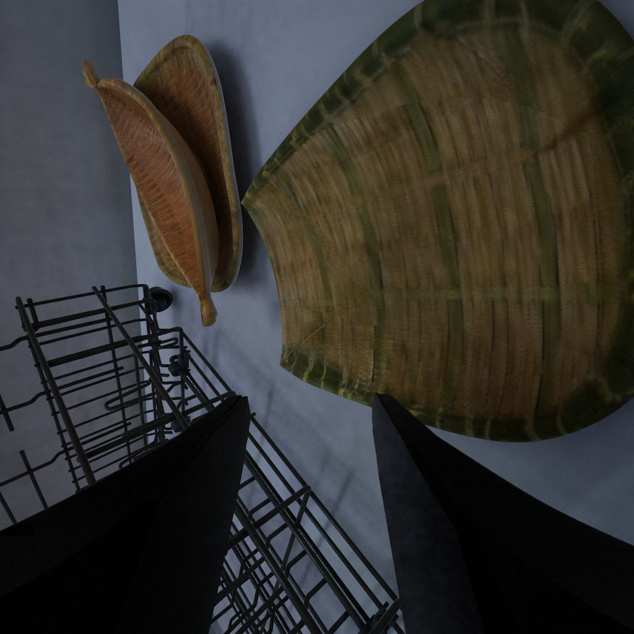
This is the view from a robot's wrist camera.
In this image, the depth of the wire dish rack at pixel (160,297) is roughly 476 millimetres.
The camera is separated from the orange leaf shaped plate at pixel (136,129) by 354 millimetres.
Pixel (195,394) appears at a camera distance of 386 millimetres.
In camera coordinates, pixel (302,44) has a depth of 221 millimetres.
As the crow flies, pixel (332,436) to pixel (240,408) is 208 millimetres.
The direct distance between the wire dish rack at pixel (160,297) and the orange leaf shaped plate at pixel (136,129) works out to 203 millimetres.
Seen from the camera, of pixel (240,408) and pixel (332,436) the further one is pixel (332,436).
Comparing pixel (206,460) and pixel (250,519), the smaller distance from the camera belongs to pixel (206,460).
